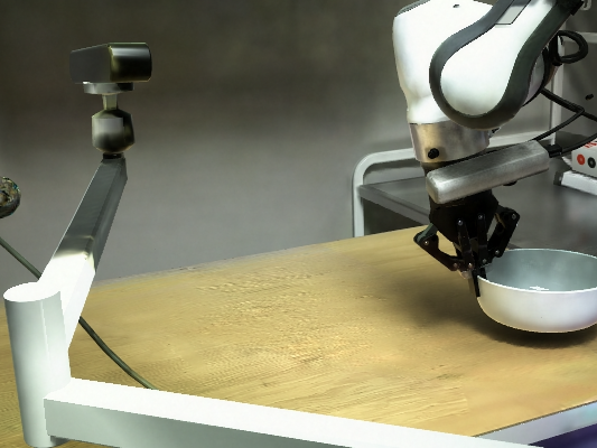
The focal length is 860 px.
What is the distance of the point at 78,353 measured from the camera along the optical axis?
1.061m

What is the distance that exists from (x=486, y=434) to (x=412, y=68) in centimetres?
39.3

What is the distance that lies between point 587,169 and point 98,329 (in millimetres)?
1071

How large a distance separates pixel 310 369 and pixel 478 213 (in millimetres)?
268

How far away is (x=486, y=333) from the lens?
1.065 metres

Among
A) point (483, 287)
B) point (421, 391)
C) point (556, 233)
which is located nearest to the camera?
point (421, 391)

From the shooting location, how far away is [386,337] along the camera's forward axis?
1065mm

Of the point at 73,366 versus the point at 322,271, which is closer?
the point at 73,366

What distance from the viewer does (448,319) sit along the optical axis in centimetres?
111.1

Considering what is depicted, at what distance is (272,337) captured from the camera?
1.081 m

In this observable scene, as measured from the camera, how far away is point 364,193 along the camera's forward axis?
185.7 centimetres

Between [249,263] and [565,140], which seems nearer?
[249,263]

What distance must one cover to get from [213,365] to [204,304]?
204 mm

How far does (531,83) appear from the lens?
2.741 ft

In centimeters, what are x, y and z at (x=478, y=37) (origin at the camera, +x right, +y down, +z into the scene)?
(17.1, -17.6, 80.7)

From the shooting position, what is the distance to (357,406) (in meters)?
0.899

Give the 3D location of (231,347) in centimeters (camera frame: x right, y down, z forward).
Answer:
(-8.3, 15.3, 105.7)
